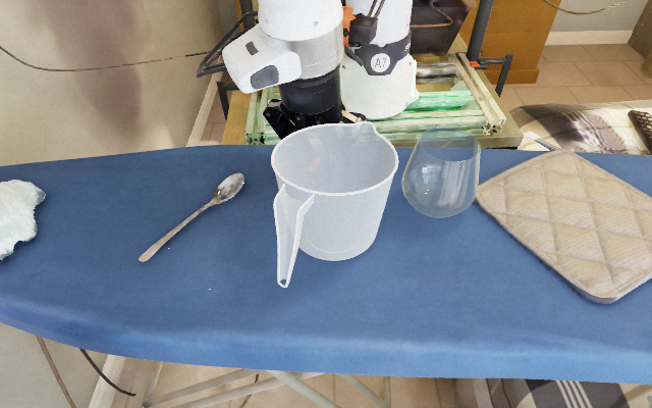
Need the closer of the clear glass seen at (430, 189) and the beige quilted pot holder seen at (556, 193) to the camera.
The clear glass
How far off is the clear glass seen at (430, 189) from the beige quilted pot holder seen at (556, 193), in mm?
205mm
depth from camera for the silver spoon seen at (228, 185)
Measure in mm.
568mm
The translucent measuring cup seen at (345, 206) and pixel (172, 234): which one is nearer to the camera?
The translucent measuring cup seen at (345, 206)
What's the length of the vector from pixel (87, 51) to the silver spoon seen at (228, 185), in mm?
915mm
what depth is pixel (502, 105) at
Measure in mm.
876mm
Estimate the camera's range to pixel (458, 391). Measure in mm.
1191mm
